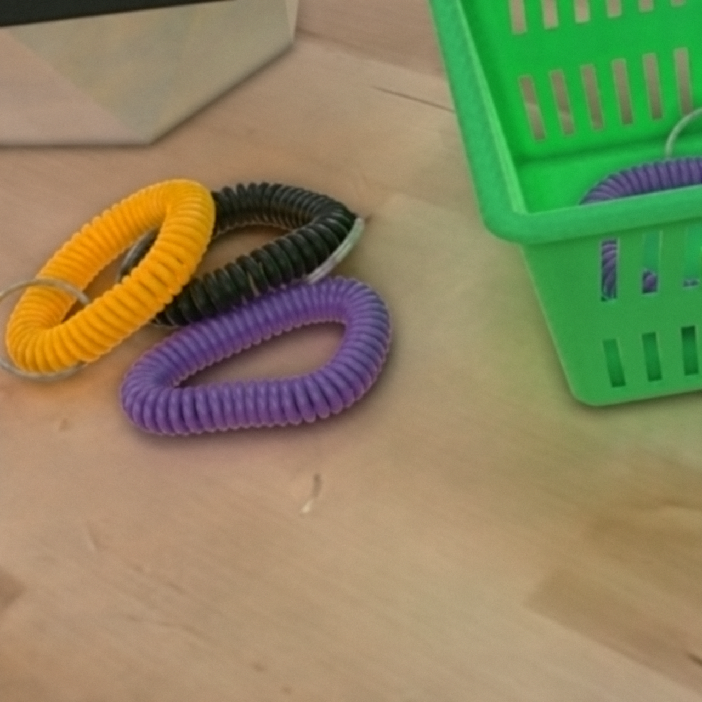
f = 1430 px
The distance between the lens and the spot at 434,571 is 0.26 m.
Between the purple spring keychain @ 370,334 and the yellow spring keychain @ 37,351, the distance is 0.07 m.
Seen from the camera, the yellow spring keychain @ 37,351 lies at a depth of 0.30 m.
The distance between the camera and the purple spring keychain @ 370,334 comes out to 0.29 m.
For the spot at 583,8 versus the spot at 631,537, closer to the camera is the spot at 631,537.
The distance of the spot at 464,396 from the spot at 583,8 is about 0.15 m.
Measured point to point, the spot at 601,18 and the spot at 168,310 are 0.12 m apart.
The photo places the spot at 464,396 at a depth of 0.29 m.
